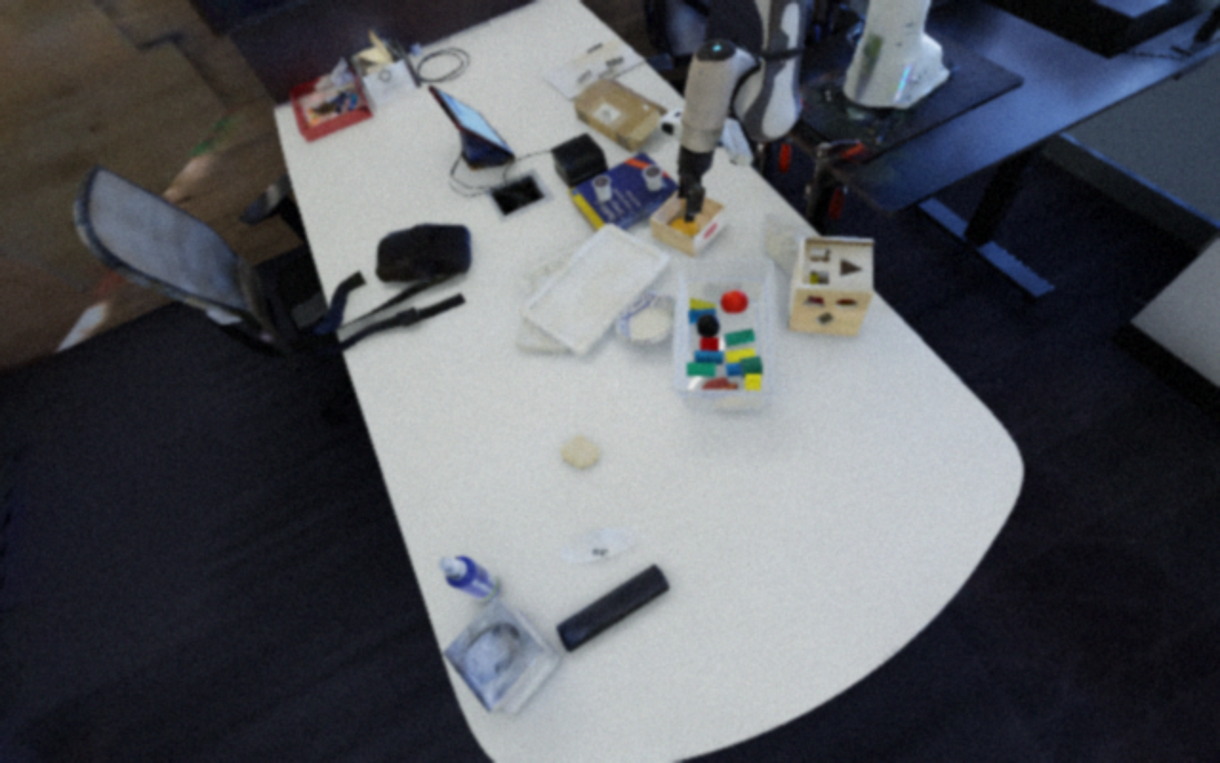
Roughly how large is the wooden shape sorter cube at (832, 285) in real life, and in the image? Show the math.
Physical size ≈ 19.7 cm
Edge pixels: (829, 333), (836, 236)
Size in the image = √((836 - 829)² + (333 - 236)²) = 97 px
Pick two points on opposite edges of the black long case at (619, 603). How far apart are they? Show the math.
Physical size ≈ 20.5 cm
Edge pixels: (561, 640), (665, 574)
Size in the image = √((665 - 561)² + (640 - 574)²) = 123 px
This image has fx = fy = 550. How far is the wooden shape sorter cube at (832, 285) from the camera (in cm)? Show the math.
Distance from the camera = focal length · physical size / size in the image = 550 · 19.7 / 97 = 111.7 cm
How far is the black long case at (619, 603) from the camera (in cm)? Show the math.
Distance from the camera = focal length · physical size / size in the image = 550 · 20.5 / 123 = 91.7 cm
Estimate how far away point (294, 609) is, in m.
1.801
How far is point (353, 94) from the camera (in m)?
1.919
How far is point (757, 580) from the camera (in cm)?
93.2
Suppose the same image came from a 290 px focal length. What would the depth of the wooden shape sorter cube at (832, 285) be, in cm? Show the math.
Distance from the camera = focal length · physical size / size in the image = 290 · 19.7 / 97 = 58.9 cm
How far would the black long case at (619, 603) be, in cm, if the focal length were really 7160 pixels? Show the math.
Distance from the camera = focal length · physical size / size in the image = 7160 · 20.5 / 123 = 1193.3 cm
